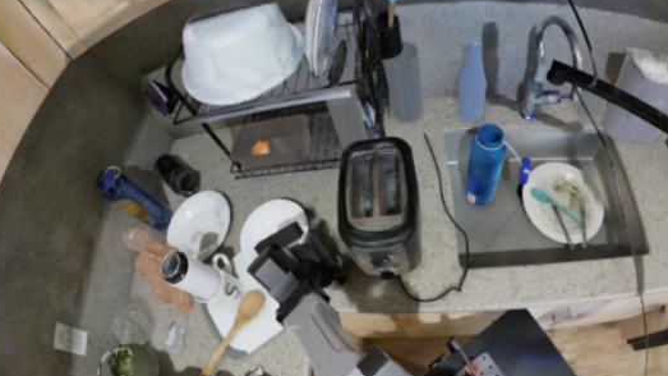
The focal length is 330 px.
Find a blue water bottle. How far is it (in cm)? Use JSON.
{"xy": [483, 172], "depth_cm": 76.7}
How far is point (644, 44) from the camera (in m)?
0.571
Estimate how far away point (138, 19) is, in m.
0.630
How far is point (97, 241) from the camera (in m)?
0.774
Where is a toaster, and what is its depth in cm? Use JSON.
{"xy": [383, 244], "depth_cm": 56.8}
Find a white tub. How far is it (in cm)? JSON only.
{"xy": [233, 33], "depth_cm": 48.5}
